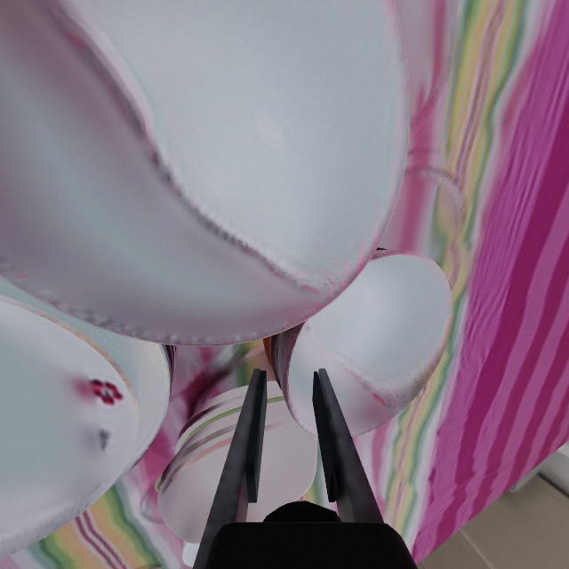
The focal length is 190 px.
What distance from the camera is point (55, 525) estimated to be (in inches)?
4.10

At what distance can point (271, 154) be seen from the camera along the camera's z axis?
0.301ft

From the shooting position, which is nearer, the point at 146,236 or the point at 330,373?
the point at 146,236

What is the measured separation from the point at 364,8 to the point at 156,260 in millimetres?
114

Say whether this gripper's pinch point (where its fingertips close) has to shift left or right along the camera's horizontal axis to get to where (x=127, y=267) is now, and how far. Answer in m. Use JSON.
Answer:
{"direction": "left", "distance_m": 0.062}

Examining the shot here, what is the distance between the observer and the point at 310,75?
0.257 ft

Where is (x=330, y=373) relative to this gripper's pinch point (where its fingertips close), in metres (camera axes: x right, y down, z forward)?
(0.038, 0.023, 0.061)

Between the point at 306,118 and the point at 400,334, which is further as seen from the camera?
the point at 400,334

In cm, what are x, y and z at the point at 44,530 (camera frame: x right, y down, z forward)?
(-13.3, 13.6, 10.4)

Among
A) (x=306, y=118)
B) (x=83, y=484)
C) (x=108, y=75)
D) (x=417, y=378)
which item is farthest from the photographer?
(x=417, y=378)

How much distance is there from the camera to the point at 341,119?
83 millimetres

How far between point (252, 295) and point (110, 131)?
0.081 meters

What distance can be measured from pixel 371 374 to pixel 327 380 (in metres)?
0.100

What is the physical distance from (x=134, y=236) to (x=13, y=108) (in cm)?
4.0

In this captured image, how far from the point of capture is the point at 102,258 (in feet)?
0.217

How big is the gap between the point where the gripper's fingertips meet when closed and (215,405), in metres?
0.095

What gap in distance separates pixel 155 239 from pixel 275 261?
0.055 m

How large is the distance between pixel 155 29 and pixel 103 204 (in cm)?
6.3

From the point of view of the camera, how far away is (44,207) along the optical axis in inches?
2.24

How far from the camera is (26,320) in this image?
84 millimetres

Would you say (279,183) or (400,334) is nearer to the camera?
(279,183)

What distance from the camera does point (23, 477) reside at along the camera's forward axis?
10.6cm

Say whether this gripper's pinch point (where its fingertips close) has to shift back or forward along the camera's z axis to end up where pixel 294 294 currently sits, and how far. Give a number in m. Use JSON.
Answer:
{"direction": "back", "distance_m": 0.018}

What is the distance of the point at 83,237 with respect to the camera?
64 mm

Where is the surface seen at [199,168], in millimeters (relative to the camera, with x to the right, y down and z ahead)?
(-38, -52, 84)

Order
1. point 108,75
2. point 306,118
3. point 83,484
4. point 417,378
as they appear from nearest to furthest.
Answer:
point 108,75 → point 306,118 → point 83,484 → point 417,378

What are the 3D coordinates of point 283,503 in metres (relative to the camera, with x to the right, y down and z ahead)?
(-0.001, 0.198, 0.169)
